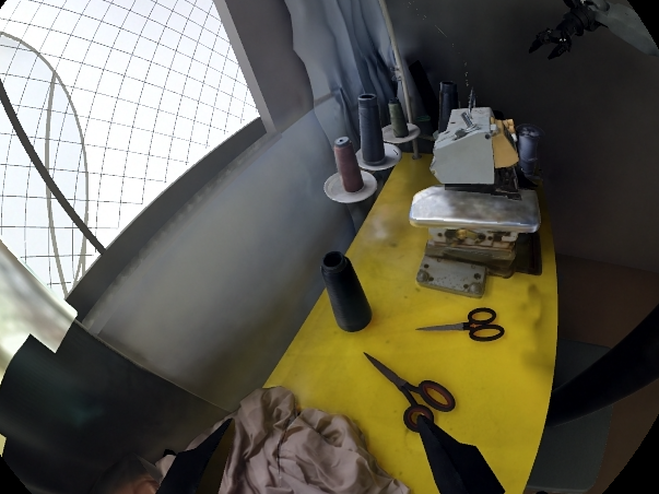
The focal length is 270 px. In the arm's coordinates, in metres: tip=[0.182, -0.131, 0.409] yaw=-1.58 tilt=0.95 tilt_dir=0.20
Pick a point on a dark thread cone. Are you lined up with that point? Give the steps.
Dark thread cone: at (344, 305)
Where the gripper would land if lowered straight down: (380, 441)
Error right in the picture ≈ -0.028 m
Error up in the picture ≈ 0.220 m
Picture right, in the arm's axes = (cos(yaw), sin(yaw)) = (cos(-1.58), sin(-1.58)) = (-0.009, -1.000)
Picture up, in the arm's axes = (-sin(yaw), cos(yaw)) = (1.000, -0.009)
Move = error right × picture right + error up × picture up = -0.028 × (-0.009, -1.000) + 0.220 × (1.000, -0.009) = (0.220, 0.026) m
Target = tip + move = (0.182, -0.131) + (0.220, 0.026) = (0.402, -0.105) m
Distance to move = √(0.220² + 0.026²) = 0.222 m
Lined up (within 0.02 m)? 0.222 ≥ 0.02, so no
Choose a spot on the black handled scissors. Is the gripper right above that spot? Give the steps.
Black handled scissors: at (473, 337)
Where the gripper would land if lowered straight down: (380, 441)
Error right in the picture ≈ 0.185 m
Error up in the picture ≈ 0.146 m
Picture right, in the arm's axes = (cos(yaw), sin(yaw)) = (cos(-1.58), sin(-1.58)) = (-0.009, -1.000)
Picture up, in the arm's axes = (-sin(yaw), cos(yaw)) = (1.000, -0.009)
Move = error right × picture right + error up × picture up = 0.185 × (-0.009, -1.000) + 0.146 × (1.000, -0.009) = (0.144, -0.186) m
Target = tip + move = (0.182, -0.131) + (0.144, -0.186) = (0.326, -0.317) m
Distance to move = √(0.144² + (-0.186)²) = 0.235 m
Lined up (within 0.02 m)? 0.235 ≥ 0.02, so no
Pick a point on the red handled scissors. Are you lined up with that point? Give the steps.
Red handled scissors: at (442, 390)
Where the gripper would land if lowered straight down: (380, 441)
Error right in the picture ≈ 0.106 m
Error up in the picture ≈ 0.066 m
Picture right, in the arm's axes = (cos(yaw), sin(yaw)) = (cos(-1.58), sin(-1.58)) = (-0.009, -1.000)
Picture up, in the arm's axes = (-sin(yaw), cos(yaw)) = (1.000, -0.009)
Move = error right × picture right + error up × picture up = 0.106 × (-0.009, -1.000) + 0.066 × (1.000, -0.009) = (0.065, -0.107) m
Target = tip + move = (0.182, -0.131) + (0.065, -0.107) = (0.247, -0.238) m
Distance to move = √(0.065² + (-0.107)²) = 0.125 m
Lined up (within 0.02 m)? 0.125 ≥ 0.02, so no
